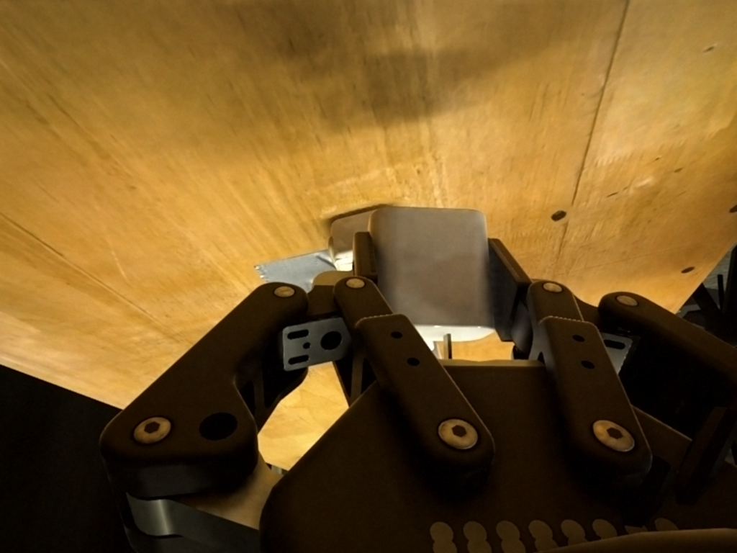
Pick the farther one: the surface at (92, 507) or the surface at (337, 496). surface at (92, 507)
depth of the surface at (401, 491)
Answer in centimetres. Leave out the unit. 6.5
What's the as-the-crow-flies distance from the surface at (510, 185) to the surface at (337, 496)? Answer in centimetres. Leave out the unit. 22.7
How far into the scene is the surface at (510, 185), counting from the camera? Answer in centimetres. Leave out the unit. 25.5
Work out how far the surface at (106, 211) is from the camera's viewpoint. Answer in centimetres. Leave out the unit. 23.2
Say whether the surface at (181, 87) sits closer to the lens than the surface at (530, 484) does. (yes/no) no
How much is the distance from the surface at (401, 491) to the surface at (92, 507)? Answer in centimetres. Leave out the unit. 56.9
